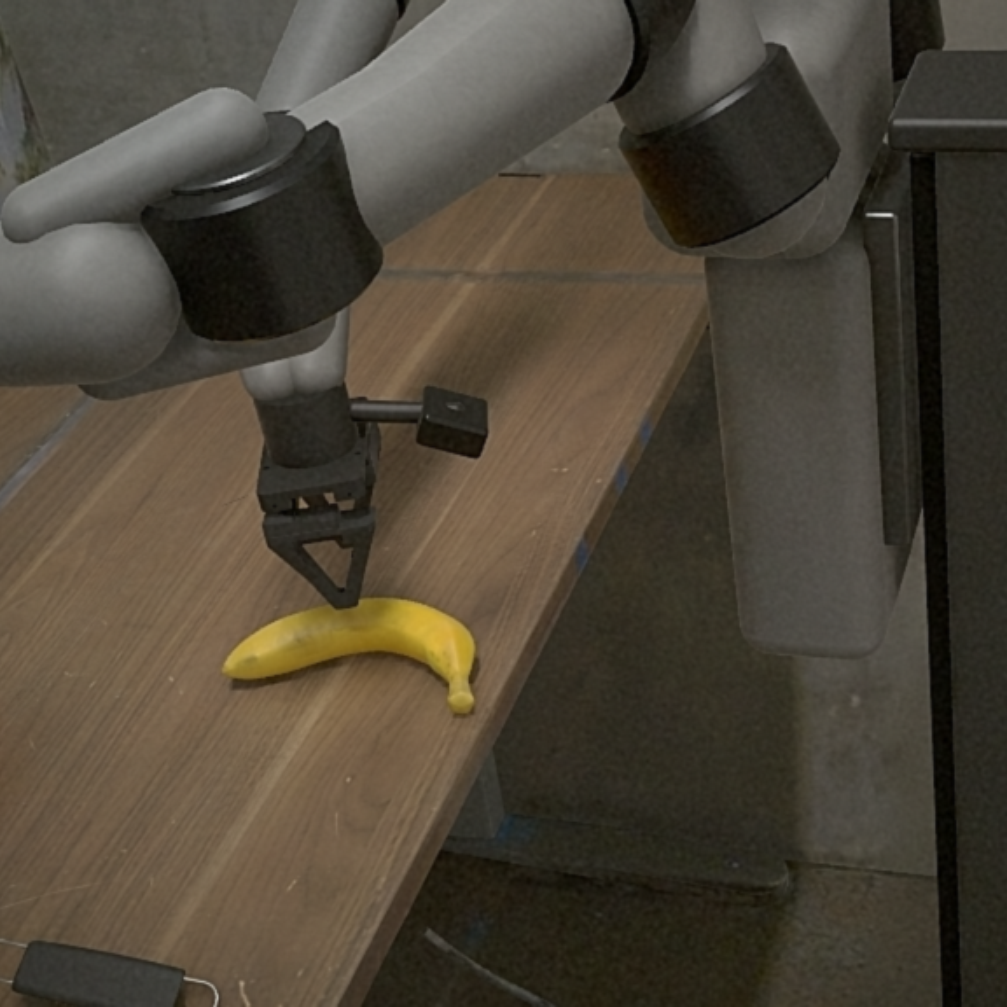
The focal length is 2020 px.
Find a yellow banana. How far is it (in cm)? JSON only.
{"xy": [273, 654], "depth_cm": 130.1}
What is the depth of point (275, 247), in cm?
79.0
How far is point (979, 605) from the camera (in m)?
1.240
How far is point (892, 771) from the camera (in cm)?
226.9
